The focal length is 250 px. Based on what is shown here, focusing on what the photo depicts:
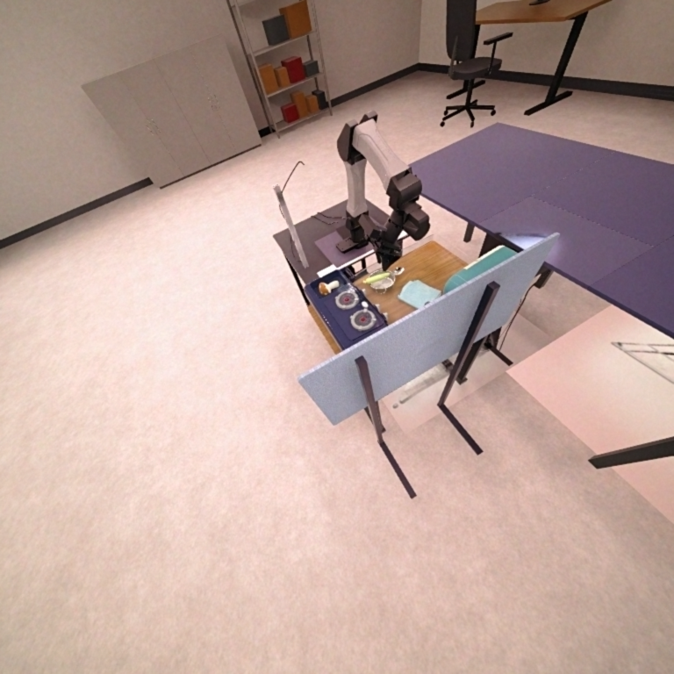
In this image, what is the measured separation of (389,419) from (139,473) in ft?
4.80

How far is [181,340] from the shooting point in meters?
1.97

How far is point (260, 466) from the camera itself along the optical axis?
1327 millimetres

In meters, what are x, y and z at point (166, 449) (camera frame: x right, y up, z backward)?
(-1.019, -0.673, -1.484)

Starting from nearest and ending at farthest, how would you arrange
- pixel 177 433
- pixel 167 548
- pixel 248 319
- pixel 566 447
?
1. pixel 566 447
2. pixel 167 548
3. pixel 177 433
4. pixel 248 319

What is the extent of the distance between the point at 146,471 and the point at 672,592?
7.599ft

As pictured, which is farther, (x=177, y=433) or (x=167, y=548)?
(x=177, y=433)

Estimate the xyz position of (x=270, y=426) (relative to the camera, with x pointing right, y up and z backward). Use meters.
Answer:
(-0.383, -0.516, -1.438)

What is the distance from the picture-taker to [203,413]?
5.148 feet

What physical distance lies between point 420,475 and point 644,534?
0.80 meters

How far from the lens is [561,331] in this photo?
1.41 metres

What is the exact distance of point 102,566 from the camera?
1214 mm

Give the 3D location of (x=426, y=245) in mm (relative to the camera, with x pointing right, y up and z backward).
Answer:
(367, 378, -1023)

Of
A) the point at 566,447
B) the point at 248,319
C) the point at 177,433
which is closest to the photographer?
the point at 566,447

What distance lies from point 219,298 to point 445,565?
2.24 m

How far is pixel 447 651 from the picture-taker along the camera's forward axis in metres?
0.87

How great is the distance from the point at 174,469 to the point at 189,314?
123.2 centimetres

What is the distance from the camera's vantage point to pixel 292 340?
1748 mm

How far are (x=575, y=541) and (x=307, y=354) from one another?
1.47 meters

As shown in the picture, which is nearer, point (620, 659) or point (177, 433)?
point (620, 659)

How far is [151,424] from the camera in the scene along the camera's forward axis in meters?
1.60

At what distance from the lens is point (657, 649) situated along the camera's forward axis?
0.79 metres

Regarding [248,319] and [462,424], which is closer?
[462,424]
